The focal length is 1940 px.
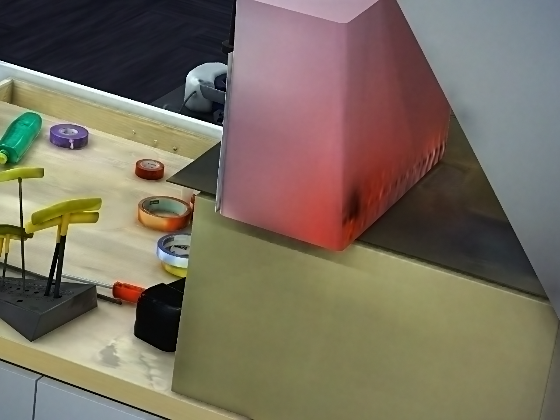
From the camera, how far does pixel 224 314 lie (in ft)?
8.964

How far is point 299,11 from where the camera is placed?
94.53 inches

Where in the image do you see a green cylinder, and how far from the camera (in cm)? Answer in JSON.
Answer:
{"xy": [14, 144], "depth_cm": 349.3}

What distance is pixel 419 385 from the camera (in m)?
2.635

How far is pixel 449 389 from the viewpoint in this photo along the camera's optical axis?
8.588 feet

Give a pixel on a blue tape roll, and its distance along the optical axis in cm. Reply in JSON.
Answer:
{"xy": [186, 240], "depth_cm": 321.3}

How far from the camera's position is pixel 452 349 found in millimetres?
2593

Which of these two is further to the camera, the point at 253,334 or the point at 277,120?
the point at 253,334

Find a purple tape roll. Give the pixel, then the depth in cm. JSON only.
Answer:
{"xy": [63, 131], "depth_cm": 362.0}

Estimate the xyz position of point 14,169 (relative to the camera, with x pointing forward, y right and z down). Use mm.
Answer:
(2926, -401, -62)

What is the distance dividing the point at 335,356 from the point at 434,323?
0.165m

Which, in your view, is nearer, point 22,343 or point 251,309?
point 251,309

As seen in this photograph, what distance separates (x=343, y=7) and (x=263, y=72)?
13.3cm

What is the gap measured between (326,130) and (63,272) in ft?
2.643

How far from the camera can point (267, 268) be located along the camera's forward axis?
2673 mm

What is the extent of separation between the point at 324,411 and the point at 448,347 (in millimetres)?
227

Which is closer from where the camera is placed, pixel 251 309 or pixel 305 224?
pixel 305 224

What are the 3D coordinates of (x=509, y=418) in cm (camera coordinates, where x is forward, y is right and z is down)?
(259.4, 30.7, 27.8)

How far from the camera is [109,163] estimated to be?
11.638 ft

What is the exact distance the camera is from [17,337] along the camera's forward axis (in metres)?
2.912
